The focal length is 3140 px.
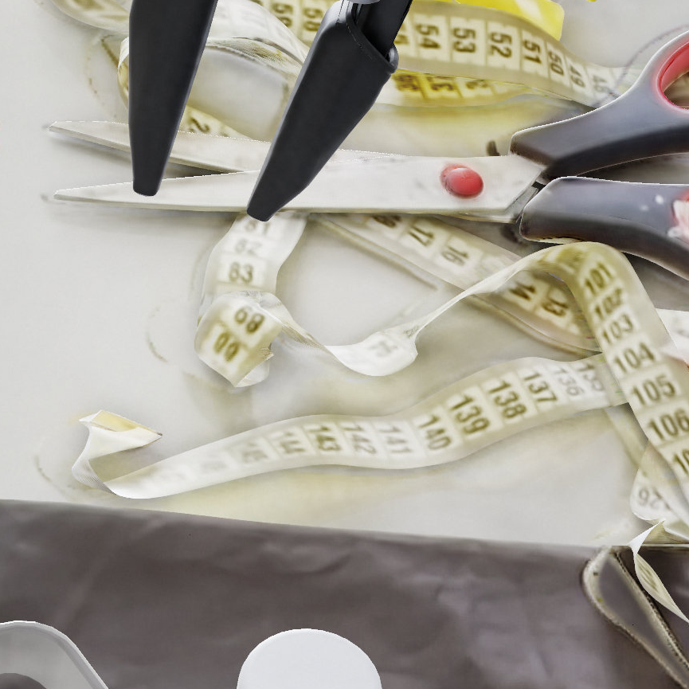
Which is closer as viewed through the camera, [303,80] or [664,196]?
[303,80]

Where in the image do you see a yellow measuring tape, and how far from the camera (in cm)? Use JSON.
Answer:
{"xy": [247, 260], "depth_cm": 81.9}

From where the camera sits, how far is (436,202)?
2.756 ft

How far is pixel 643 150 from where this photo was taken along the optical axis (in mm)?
864

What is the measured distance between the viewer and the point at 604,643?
754 millimetres

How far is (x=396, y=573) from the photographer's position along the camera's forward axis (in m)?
0.75

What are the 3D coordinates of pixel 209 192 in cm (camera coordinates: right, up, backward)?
(-3.6, 4.0, -83.5)

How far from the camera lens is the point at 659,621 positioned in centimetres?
76.0

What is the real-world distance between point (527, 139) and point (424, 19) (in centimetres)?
4.4

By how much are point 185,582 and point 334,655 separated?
0.20 metres

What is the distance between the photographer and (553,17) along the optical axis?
2.910ft

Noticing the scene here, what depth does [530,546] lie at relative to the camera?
76.2 centimetres

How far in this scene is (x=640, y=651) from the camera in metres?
0.76

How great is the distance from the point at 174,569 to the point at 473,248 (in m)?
0.14

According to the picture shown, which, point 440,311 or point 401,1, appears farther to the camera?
point 440,311

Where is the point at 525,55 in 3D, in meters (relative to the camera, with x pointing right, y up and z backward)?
(0.049, 0.079, -0.858)

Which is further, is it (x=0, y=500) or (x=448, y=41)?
(x=448, y=41)

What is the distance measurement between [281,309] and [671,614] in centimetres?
12.4
